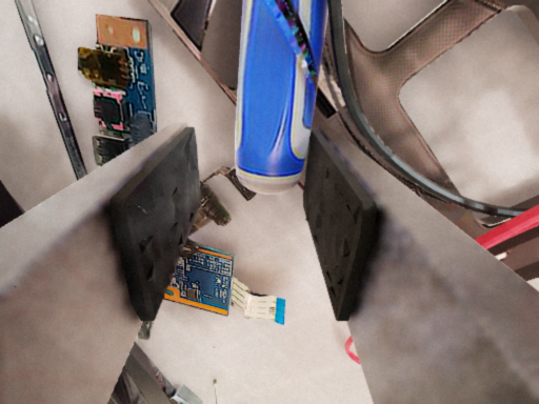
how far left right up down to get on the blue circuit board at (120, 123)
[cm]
Left by 5 centimetres / up by 1 centimetre.
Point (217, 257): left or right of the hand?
Left.
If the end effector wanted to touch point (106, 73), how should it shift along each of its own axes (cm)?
Left by 5 centimetres / up by 2 centimetres / forward by 3 centimetres.
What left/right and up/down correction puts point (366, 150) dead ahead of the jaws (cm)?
Right by 4 centimetres / up by 0 centimetres.
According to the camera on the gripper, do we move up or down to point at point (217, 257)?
Down.
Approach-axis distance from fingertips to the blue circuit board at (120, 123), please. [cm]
Approx. 3 centimetres.
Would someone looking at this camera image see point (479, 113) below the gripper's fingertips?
No.
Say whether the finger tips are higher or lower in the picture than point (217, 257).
The finger tips are higher in the picture.
